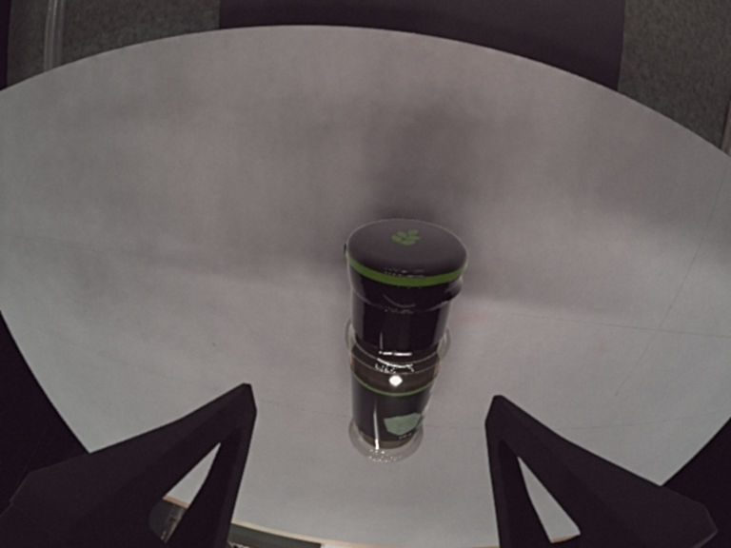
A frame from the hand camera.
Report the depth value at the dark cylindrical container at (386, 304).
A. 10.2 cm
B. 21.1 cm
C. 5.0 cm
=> A.
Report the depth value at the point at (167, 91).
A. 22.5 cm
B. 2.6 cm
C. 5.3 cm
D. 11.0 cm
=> D.
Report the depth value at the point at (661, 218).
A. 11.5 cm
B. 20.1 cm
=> A.
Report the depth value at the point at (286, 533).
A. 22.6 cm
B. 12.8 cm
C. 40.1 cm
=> C.
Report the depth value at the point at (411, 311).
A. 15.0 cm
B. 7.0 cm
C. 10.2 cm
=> C.
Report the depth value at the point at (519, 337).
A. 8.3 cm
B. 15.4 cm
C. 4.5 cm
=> B.
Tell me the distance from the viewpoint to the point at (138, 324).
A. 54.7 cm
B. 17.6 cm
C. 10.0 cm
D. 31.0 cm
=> B.
